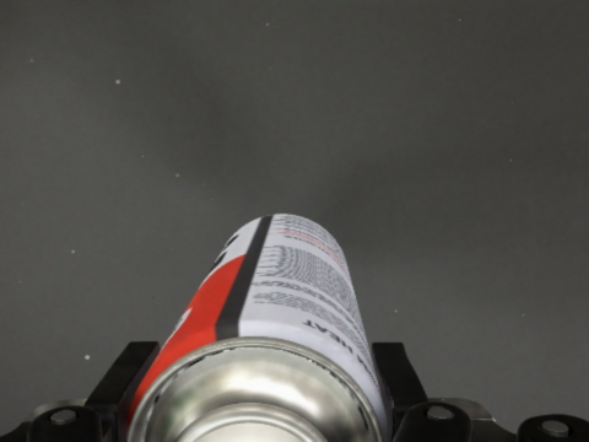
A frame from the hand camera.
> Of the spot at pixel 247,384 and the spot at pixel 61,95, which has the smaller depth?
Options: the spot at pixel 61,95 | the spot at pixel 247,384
the spot at pixel 247,384
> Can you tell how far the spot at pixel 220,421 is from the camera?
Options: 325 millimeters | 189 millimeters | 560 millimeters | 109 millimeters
109 millimeters
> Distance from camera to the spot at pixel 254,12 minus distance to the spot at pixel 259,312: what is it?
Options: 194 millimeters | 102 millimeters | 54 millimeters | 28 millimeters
194 millimeters
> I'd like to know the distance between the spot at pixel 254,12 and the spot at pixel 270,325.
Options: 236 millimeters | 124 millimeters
236 millimeters
